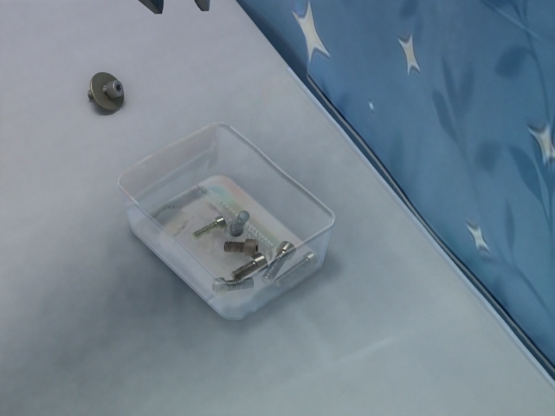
<question>The surface at 275,12: how much farther than the surface at 385,350?
A: 24.1 cm B: 47.4 cm C: 93.0 cm</question>
<answer>A</answer>
<question>Need the closer of the surface at 348,295 and the surface at 7,56 to the camera.
A: the surface at 348,295 B: the surface at 7,56</question>
<answer>A</answer>
<question>Find the distance between the washer at 101,100 and the camera.
A: 127.6 cm B: 224.4 cm C: 72.5 cm D: 394.7 cm</question>
<answer>A</answer>
<question>What's the depth of the small bolt at 218,221 in this frame?
A: 118.2 cm B: 63.9 cm C: 218.8 cm</question>
<answer>A</answer>
<question>How far do you reckon the small bolt at 218,221 is from the washer at 101,100?
A: 31.1 cm B: 4.6 cm C: 8.7 cm D: 16.5 cm</question>
<answer>D</answer>
<question>what's the real distance the surface at 200,5 to the surface at 447,83
A: 18.2 cm B: 8.6 cm</question>
<answer>A</answer>
<question>What's the range from the camera to the surface at 200,5?
A: 46.7 cm B: 21.3 cm C: 102.2 cm D: 223.8 cm</question>
<answer>C</answer>
<question>Let me know the depth of the surface at 447,83.
A: 108.9 cm B: 226.6 cm</question>
<answer>A</answer>
